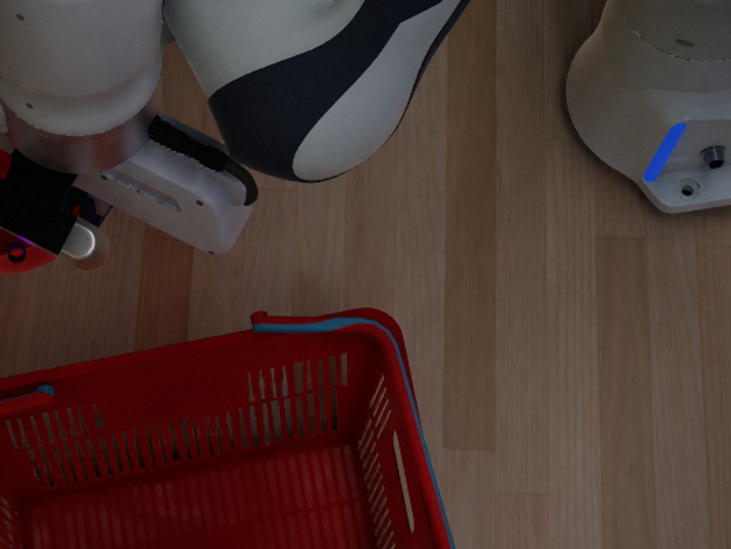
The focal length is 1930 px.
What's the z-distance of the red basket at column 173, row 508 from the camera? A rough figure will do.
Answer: 128 centimetres
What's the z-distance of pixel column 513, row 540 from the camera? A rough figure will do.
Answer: 128 centimetres
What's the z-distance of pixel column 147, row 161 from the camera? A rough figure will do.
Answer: 103 centimetres
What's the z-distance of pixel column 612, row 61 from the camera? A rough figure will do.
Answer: 131 centimetres
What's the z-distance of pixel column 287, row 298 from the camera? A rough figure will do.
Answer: 135 centimetres
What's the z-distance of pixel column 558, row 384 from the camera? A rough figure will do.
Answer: 133 centimetres
